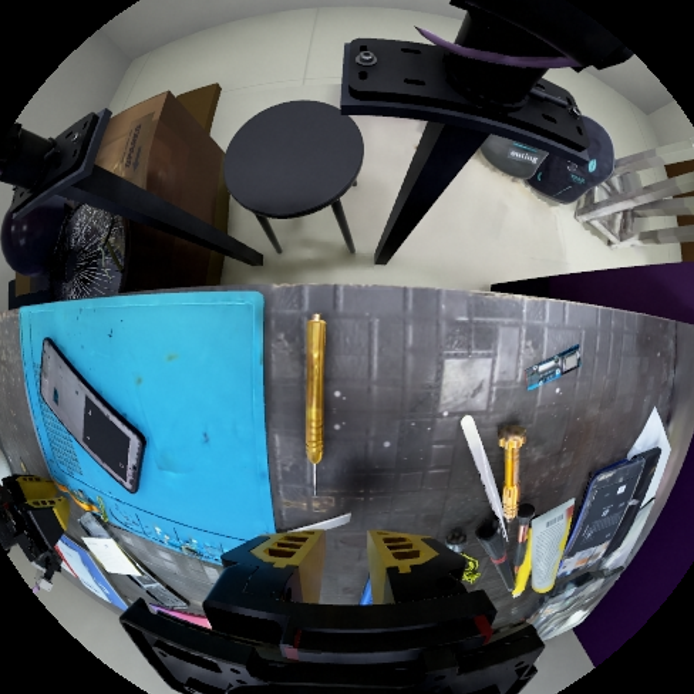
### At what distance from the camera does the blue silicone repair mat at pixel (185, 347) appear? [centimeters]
15.9

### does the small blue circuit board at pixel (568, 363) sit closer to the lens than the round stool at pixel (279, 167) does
Yep.

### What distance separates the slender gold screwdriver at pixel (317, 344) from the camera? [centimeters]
14.9

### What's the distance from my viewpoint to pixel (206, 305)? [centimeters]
15.5

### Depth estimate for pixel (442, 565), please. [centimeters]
6.3

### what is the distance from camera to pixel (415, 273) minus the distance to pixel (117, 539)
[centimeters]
78.0

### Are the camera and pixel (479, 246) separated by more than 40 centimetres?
Yep.

